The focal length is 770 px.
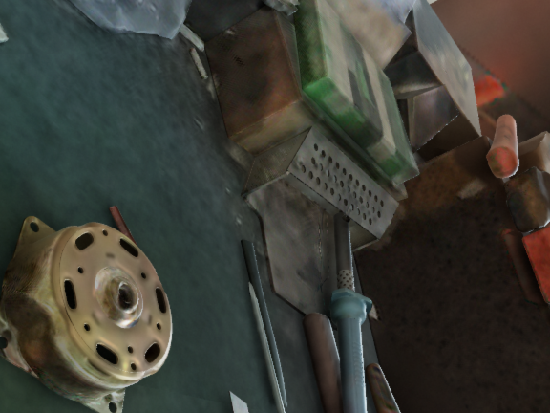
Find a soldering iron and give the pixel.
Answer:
[350,310]

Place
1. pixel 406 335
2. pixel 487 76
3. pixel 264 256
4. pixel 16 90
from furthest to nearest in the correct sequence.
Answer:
pixel 487 76 > pixel 406 335 > pixel 264 256 > pixel 16 90

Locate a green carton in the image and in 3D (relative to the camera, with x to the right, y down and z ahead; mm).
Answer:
[326, 41], at (40, -128, 597)

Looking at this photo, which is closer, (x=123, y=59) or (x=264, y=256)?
(x=123, y=59)

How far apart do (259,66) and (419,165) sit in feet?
0.655

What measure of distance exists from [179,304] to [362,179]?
24.8 centimetres

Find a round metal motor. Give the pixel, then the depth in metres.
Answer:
[55, 340], 0.333 metres

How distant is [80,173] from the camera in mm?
429

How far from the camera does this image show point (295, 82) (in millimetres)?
573

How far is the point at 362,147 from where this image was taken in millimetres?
639

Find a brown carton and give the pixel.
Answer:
[266, 44]

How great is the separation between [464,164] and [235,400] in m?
0.340

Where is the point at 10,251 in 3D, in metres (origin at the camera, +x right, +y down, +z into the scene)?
(-0.123, 0.021, 0.362)

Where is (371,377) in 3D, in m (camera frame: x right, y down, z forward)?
(0.079, 0.138, 0.628)

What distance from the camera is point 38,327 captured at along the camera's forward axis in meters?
0.337

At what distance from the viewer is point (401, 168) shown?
0.666m

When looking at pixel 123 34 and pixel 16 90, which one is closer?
pixel 16 90

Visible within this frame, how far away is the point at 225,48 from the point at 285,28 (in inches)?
2.00

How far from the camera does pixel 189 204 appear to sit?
513mm

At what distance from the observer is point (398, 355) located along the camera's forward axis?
66.1 cm

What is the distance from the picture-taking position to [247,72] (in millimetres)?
598
